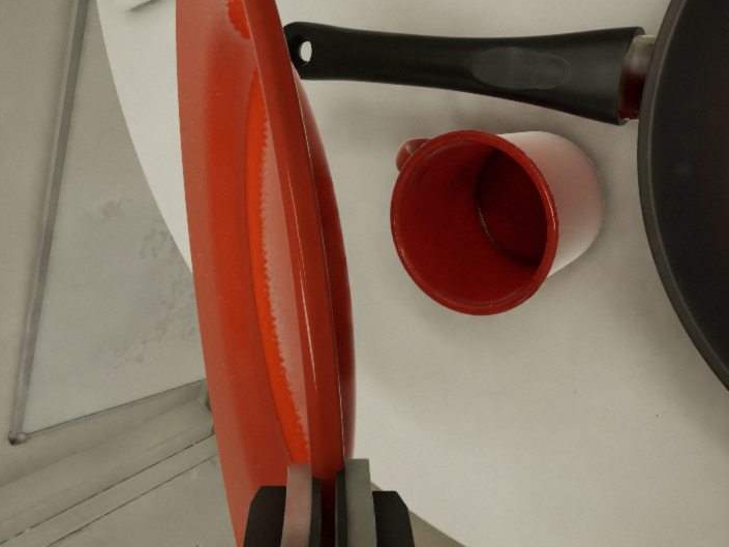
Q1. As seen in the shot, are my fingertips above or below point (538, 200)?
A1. below

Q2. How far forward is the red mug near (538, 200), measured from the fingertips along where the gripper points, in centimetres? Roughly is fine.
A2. 27

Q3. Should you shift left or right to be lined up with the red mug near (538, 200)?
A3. right

